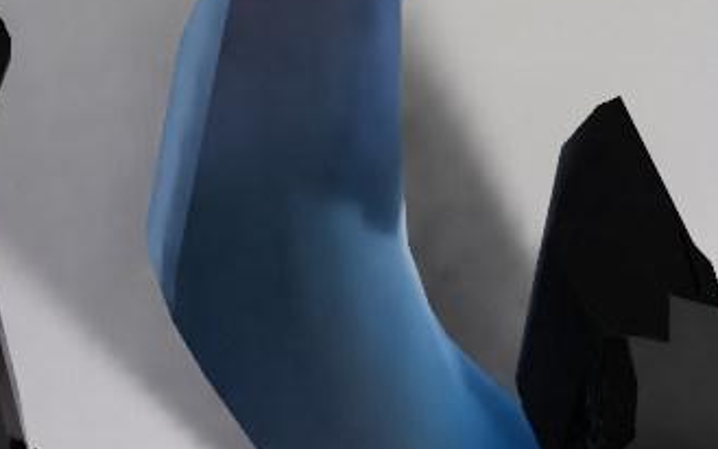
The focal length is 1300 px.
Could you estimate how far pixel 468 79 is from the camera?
21.9 cm

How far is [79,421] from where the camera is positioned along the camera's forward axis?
0.786ft

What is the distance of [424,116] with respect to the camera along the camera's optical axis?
22.1 cm

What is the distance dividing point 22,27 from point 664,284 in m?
0.147

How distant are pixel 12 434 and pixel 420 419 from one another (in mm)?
41

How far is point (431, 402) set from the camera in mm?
133

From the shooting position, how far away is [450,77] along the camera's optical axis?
0.219 metres

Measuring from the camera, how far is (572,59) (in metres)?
0.217

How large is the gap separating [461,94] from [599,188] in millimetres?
103

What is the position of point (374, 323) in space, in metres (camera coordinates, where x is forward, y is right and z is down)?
(0.124, 0.001, 0.009)

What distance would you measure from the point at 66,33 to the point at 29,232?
0.037 metres

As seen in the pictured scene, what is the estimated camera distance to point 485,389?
150 millimetres

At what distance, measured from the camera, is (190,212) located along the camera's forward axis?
0.111 m

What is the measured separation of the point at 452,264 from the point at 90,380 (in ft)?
0.230

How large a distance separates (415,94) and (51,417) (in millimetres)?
91

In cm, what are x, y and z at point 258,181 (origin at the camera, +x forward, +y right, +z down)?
(10.9, -0.8, -0.4)

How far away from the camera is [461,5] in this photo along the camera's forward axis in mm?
216

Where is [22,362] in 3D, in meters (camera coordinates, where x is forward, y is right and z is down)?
(0.238, -0.062, 0.026)
